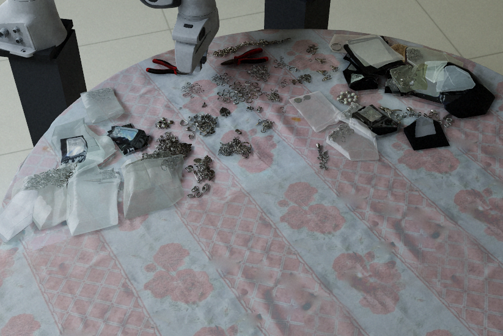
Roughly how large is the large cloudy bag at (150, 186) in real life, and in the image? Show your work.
Actual size: about 12.0 cm
Endpoints: (123, 191), (180, 182)
Size in pixels = sqrt((180 - 123)^2 + (191 - 182)^2) = 58 px
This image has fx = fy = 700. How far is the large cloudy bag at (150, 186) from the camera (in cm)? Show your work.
Distance = focal length * actual size / size in pixels = 700 * 12.0 / 58 = 144.8 cm
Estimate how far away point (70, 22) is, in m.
1.906
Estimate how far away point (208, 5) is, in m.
1.561
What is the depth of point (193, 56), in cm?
157.9
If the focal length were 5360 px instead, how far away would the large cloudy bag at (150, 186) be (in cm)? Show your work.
Distance = focal length * actual size / size in pixels = 5360 * 12.0 / 58 = 1109.0 cm
